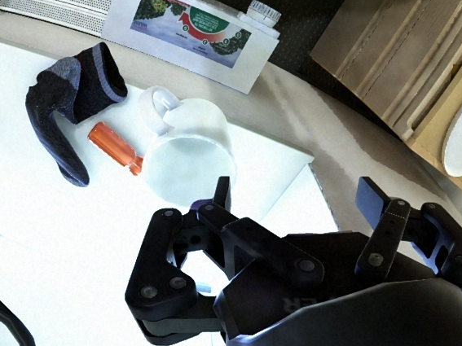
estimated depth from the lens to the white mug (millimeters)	210
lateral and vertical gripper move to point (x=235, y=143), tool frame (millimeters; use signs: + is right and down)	-53, 24
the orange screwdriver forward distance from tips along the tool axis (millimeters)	113
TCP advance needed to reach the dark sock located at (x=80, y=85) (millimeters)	100
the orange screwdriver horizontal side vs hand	left
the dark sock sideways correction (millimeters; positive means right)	-233
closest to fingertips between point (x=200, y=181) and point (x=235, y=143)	point (x=200, y=181)
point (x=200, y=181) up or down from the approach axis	down
